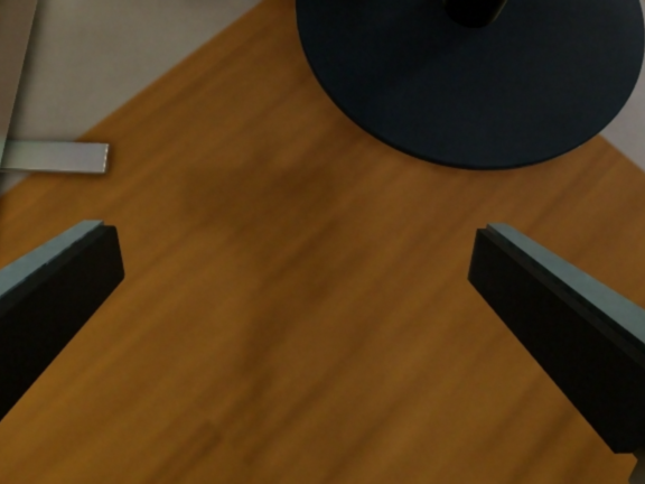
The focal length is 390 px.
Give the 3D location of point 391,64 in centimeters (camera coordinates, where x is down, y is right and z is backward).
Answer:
(-23.1, 8.9, -51.5)

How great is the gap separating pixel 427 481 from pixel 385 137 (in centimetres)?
38.8

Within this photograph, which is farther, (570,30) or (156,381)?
(570,30)

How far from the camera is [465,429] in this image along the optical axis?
428 mm

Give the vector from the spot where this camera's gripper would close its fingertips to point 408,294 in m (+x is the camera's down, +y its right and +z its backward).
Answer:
(0.058, 0.104, -0.374)

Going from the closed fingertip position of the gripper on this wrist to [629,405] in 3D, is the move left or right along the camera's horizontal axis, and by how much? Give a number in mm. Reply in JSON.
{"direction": "right", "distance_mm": 40}

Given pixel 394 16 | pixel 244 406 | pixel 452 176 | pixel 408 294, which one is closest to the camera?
pixel 244 406

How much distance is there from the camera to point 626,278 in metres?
0.479

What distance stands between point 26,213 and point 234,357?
30.3 centimetres

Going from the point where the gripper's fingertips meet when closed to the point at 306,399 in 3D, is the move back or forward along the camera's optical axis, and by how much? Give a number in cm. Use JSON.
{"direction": "forward", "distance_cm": 34.0}

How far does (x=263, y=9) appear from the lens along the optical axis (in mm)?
540

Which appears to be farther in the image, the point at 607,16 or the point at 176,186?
the point at 607,16

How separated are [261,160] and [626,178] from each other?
18.09 inches

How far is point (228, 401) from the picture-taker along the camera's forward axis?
0.419 m

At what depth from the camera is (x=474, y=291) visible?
0.464 metres

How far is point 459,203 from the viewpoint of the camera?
489 millimetres

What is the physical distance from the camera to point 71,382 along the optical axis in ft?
1.356

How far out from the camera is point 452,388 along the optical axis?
437 mm

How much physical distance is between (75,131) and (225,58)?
0.697ft

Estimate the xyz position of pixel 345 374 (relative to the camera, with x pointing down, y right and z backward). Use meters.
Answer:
(0.146, 0.025, -0.433)

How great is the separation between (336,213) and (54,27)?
17.96 inches

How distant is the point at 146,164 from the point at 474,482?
1.689 ft

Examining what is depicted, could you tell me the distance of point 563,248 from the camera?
48.3 centimetres

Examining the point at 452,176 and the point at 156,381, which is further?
the point at 452,176

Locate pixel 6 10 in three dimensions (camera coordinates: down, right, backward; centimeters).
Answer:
(-27.0, -37.1, -44.6)

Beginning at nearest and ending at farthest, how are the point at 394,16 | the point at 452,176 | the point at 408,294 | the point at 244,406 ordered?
the point at 244,406
the point at 408,294
the point at 452,176
the point at 394,16

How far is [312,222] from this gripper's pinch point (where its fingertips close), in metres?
0.388
